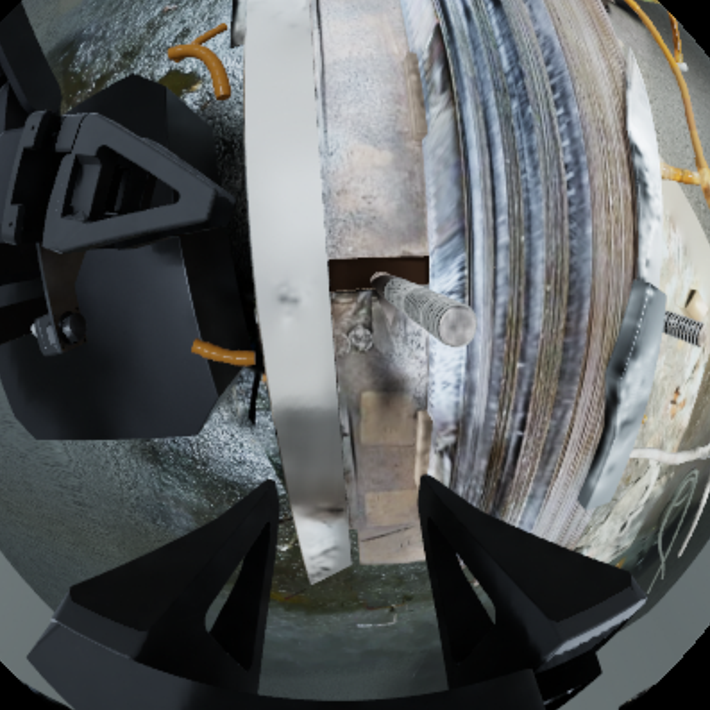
Query: From this vantage point, how far off is the spot at (145, 267)? Reply in plain English.
Result: Roughly 37.3 cm from the viewpoint.
Query: Find the distance between the grey knife located at (630, 347) and the camera. Reply in plain English.
Result: That's 7.2 cm.
Query: how far apart the grey knife located at (630, 347) and the threaded rod located at (456, 331)
Reply in plain English.
Result: roughly 5.8 cm
Query: nearer the camera? the spot at (483, 262) or the spot at (38, 324)
Reply in plain English.
Result: That's the spot at (483, 262).
Query: Ranking the threaded rod located at (456, 331) and the spot at (117, 299) by distance from the camera, which comes out farther? Reply in plain English.
Result: the spot at (117, 299)
Query: If you measured from the camera, how much farther would the spot at (308, 247) be than the spot at (639, 355)? Reply in plain English.
Result: That's about 6.5 cm.
Query: I'd like the distance from the camera to the spot at (143, 385). Reply in plain English.
Result: About 42.6 cm.
Query: Measure the straight-line distance from the spot at (308, 247) to the spot at (483, 262). Reply in plain English.
Result: Around 7.7 cm.
